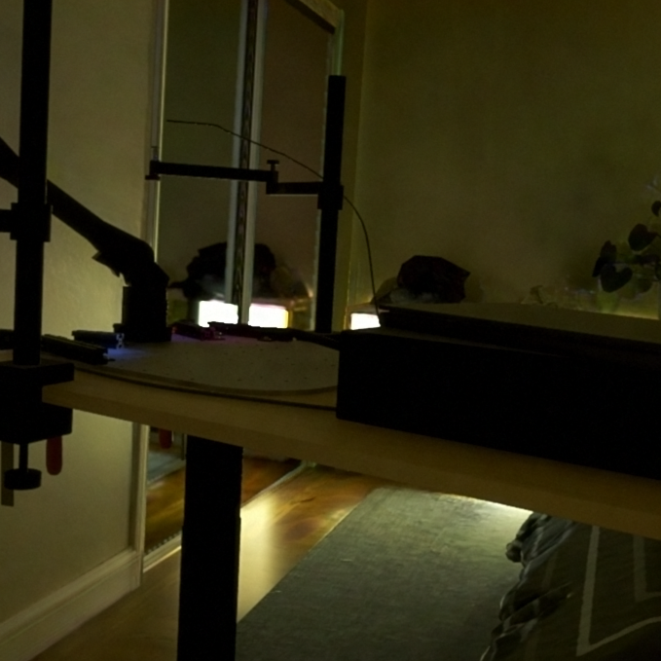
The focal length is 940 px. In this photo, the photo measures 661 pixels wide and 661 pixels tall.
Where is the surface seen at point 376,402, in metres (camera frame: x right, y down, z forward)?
(0.044, 0.069, 0.892)

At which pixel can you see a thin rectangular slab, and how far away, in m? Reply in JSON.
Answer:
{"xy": [646, 337], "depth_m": 0.771}

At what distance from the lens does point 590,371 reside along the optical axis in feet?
2.530

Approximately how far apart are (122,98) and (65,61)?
0.268 m

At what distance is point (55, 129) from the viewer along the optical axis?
222.1 cm

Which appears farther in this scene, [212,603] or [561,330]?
[212,603]

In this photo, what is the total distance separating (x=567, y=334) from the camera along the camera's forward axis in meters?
0.790

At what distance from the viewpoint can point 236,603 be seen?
5.113 feet

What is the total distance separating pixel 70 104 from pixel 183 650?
1.361 meters

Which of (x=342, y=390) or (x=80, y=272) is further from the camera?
(x=80, y=272)

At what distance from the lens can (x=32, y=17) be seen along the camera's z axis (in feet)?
3.211

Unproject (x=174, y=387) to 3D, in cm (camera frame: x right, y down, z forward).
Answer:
(-16.9, 6.2, 102.0)

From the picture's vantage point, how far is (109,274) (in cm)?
251.2

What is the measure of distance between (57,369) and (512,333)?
19.83 inches

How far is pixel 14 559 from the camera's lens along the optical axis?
7.299 ft

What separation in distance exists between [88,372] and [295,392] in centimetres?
25.5

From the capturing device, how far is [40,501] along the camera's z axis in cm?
230.6
